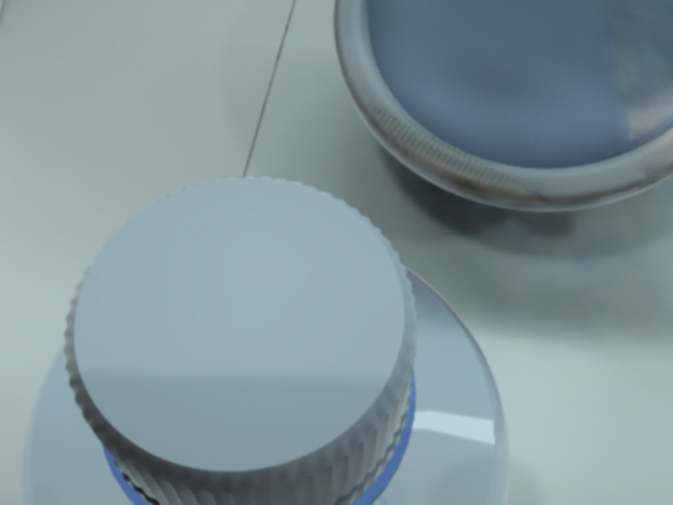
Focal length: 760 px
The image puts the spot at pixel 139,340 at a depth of 6 cm.
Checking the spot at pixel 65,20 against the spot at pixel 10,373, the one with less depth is the spot at pixel 10,373.
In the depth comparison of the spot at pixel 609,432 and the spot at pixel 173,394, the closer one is the spot at pixel 173,394.
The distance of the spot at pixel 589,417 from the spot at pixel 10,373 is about 23 cm.
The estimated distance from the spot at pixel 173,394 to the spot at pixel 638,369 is 29 cm.
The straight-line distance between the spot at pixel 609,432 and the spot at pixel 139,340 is 27 cm.
